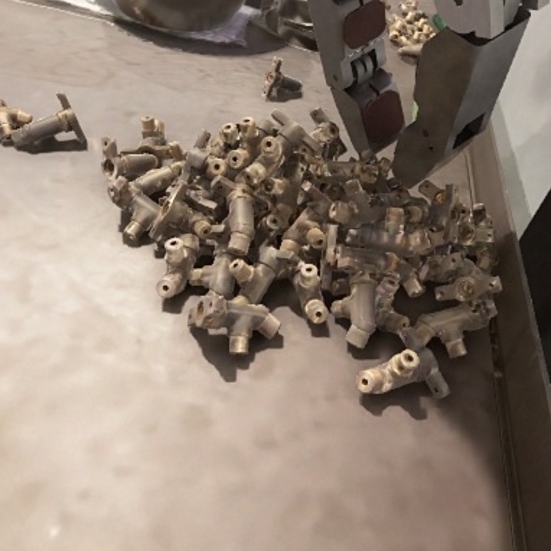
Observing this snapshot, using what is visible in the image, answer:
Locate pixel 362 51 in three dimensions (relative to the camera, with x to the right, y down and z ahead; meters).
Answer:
(0.055, -0.142, 0.305)

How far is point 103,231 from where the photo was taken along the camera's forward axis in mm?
296

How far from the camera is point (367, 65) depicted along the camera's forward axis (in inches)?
12.25

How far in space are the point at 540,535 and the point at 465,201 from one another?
24.6 centimetres

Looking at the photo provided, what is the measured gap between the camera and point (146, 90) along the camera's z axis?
42.9 cm

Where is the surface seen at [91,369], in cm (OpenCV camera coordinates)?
(-8.2, 4.1, 23.2)

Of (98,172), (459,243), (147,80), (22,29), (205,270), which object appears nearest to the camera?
(205,270)

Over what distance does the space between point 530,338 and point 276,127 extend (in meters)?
0.181

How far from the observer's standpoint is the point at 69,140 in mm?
356

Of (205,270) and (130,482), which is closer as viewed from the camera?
(130,482)

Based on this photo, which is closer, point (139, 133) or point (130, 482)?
point (130, 482)

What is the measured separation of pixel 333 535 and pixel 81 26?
0.518m

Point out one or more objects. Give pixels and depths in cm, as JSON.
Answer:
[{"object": "valve", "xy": [175, 212], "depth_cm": 27.8}]

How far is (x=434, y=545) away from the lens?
202 mm

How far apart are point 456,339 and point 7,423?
0.209 m

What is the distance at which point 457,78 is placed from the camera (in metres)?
0.224

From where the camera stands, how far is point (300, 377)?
0.246 m

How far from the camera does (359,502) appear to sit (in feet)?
0.686
